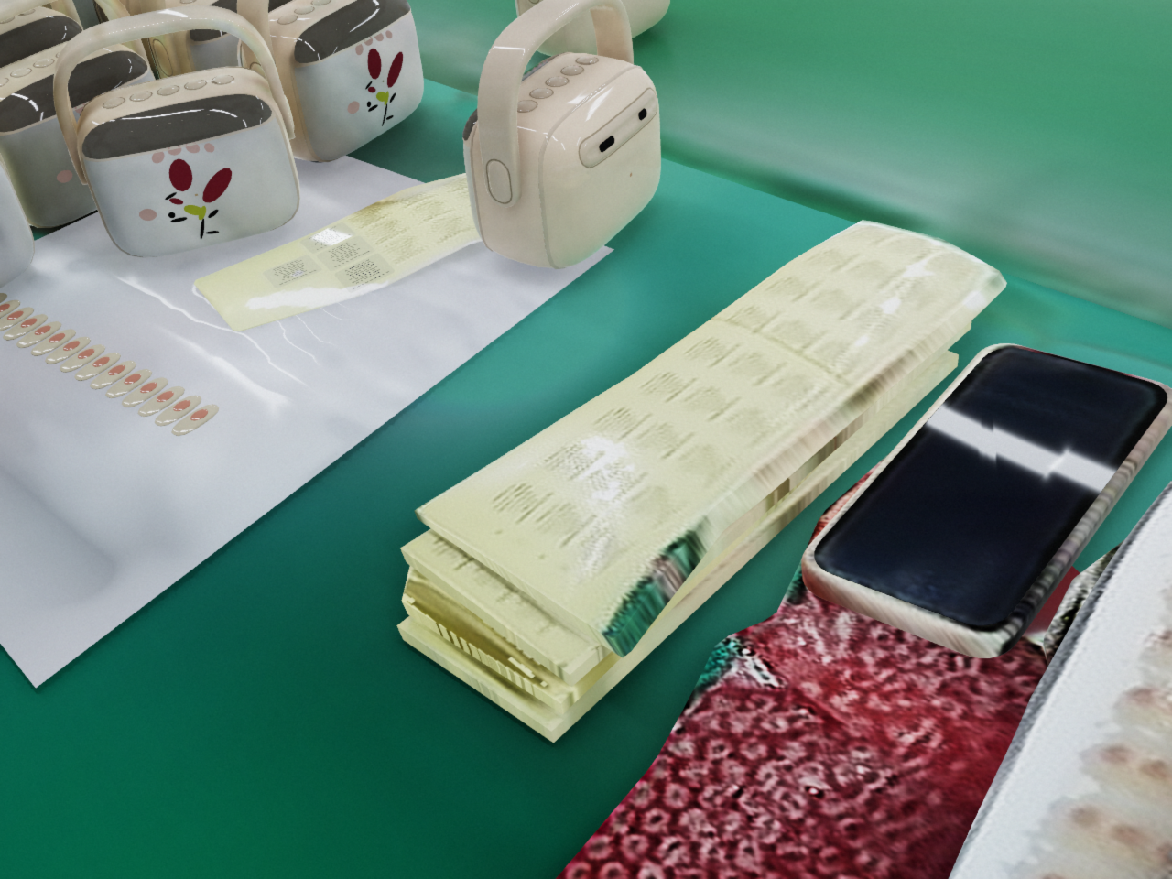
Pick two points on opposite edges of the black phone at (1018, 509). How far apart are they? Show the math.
Physical size ≈ 8.3 cm
Edges: (909, 432), (1080, 553)
Apparent size = √((1080 - 909)² + (553 - 432)²) = 209 px
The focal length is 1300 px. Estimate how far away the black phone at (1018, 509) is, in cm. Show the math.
Distance = focal length · physical size / apparent size = 1300 · 8.3 / 209 = 51.6 cm
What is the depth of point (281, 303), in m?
0.659
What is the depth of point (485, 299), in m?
0.648
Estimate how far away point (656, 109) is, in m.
0.656
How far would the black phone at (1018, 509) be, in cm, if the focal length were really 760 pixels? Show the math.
Distance = focal length · physical size / apparent size = 760 · 8.3 / 209 = 30.2 cm
